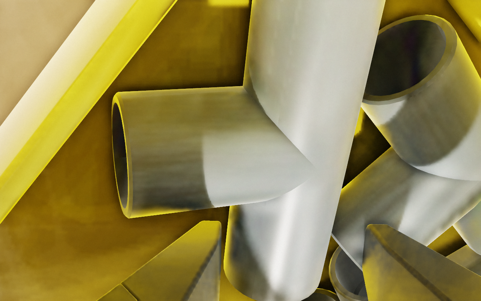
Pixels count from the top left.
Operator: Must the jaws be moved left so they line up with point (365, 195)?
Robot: No.
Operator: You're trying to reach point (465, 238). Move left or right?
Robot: My answer: right.
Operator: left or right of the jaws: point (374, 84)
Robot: Right, as far as I can tell.
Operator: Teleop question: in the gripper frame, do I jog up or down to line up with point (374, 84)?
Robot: It's up in the gripper's frame.
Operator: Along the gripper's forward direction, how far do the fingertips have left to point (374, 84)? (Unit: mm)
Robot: Point (374, 84) is 10 mm ahead.
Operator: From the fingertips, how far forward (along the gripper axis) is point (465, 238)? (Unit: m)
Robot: About 0.020 m.
